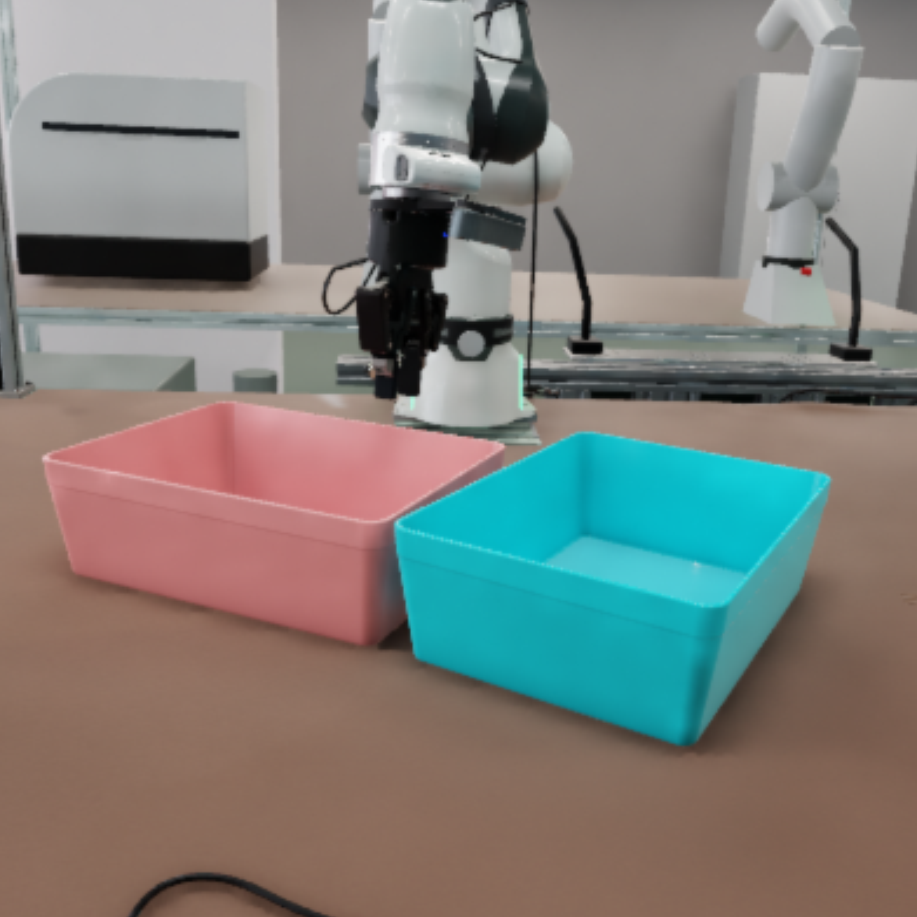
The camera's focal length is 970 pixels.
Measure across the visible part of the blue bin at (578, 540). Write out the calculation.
Real size ≈ 27.6 cm
Opposite edges: (427, 505), (779, 618)
Size in pixels = √((779 - 427)² + (618 - 505)²) = 370 px
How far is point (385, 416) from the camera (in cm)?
138.6
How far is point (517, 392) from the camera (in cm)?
130.1
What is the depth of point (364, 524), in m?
0.68
